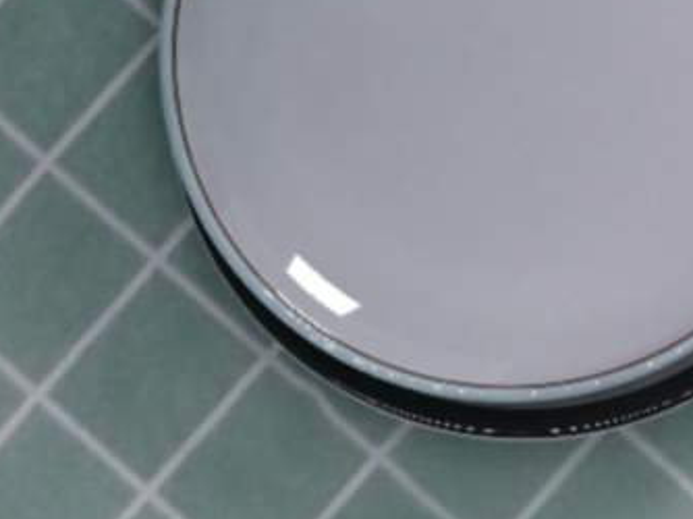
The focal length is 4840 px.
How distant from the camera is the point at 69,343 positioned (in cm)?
126.7

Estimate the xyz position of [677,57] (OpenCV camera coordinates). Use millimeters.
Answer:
(86, -52, 1256)

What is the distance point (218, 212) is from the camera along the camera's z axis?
1.240 meters

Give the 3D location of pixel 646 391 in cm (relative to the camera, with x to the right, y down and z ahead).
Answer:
(7.7, 3.4, 123.9)

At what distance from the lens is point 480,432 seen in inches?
48.76

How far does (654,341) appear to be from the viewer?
1.240 metres

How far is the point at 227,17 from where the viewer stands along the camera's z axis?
125.2 cm

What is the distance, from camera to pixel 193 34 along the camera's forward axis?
4.090 feet

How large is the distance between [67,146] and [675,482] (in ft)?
0.597

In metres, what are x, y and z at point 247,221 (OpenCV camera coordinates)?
(-0.025, -0.010, 1.244)

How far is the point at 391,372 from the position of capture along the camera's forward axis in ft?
4.050

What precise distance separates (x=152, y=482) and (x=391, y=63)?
0.126 meters

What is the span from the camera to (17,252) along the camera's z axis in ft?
4.168

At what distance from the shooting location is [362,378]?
124.1cm

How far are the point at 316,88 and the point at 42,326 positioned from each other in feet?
0.314
